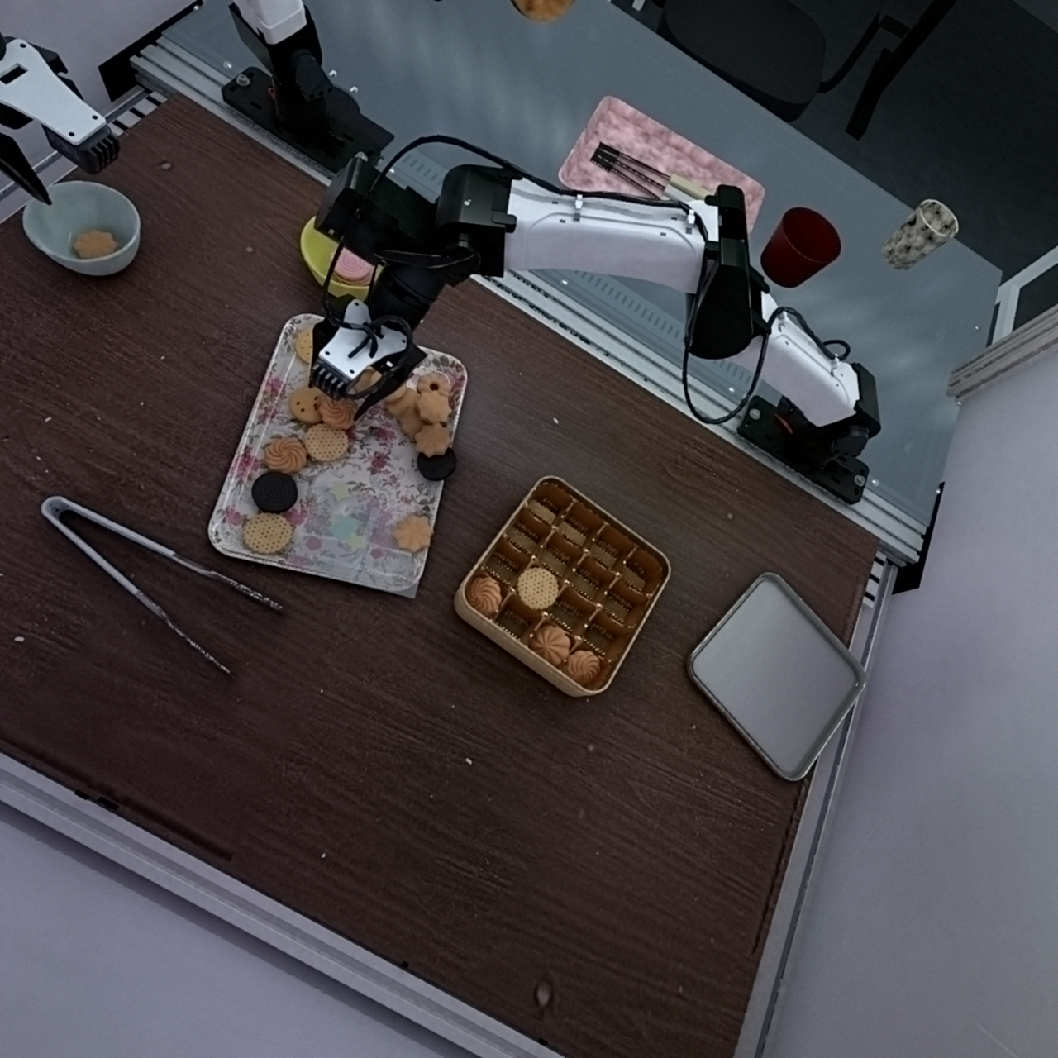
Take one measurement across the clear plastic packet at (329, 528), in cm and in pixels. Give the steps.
Physical size ≈ 6.6 cm
Edge pixels: (305, 518), (363, 543)
Size in the image = √((363 - 305)² + (543 - 518)²) = 63 px
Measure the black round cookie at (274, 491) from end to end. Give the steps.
Physical size ≈ 4.7 cm
Edge pixels: (274, 471), (274, 513)
Size in the image = 513 - 471 = 42 px
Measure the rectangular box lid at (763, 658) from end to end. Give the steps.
Physical size ≈ 19.1 cm
Edge pixels: (723, 615), (833, 734)
Size in the image = √((833 - 723)² + (734 - 615)²) = 162 px
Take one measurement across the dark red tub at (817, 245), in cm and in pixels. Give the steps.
Physical size ≈ 9.4 cm
Edge pixels: (779, 222), (816, 273)
Size in the image = √((816 - 779)² + (273 - 222)²) = 63 px
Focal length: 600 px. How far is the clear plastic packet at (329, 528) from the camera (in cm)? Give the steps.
Distance = focal length × physical size / size in the image = 600 × 6.6 / 63 = 62.9 cm
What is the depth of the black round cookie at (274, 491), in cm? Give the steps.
Distance = focal length × physical size / size in the image = 600 × 4.7 / 42 = 67.1 cm
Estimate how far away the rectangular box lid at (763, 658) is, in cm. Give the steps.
Distance = focal length × physical size / size in the image = 600 × 19.1 / 162 = 70.7 cm
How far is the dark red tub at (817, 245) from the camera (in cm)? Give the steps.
Distance = focal length × physical size / size in the image = 600 × 9.4 / 63 = 89.5 cm
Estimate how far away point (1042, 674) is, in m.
0.602
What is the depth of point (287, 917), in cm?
53.8
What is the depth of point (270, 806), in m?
0.558
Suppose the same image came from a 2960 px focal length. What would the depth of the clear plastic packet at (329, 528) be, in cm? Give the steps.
Distance = focal length × physical size / size in the image = 2960 × 6.6 / 63 = 310.1 cm
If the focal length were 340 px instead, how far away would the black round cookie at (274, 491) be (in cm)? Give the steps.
Distance = focal length × physical size / size in the image = 340 × 4.7 / 42 = 38.0 cm
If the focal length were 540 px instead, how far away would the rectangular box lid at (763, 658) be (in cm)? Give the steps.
Distance = focal length × physical size / size in the image = 540 × 19.1 / 162 = 63.7 cm
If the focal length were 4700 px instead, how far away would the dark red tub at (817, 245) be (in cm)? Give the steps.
Distance = focal length × physical size / size in the image = 4700 × 9.4 / 63 = 701.3 cm
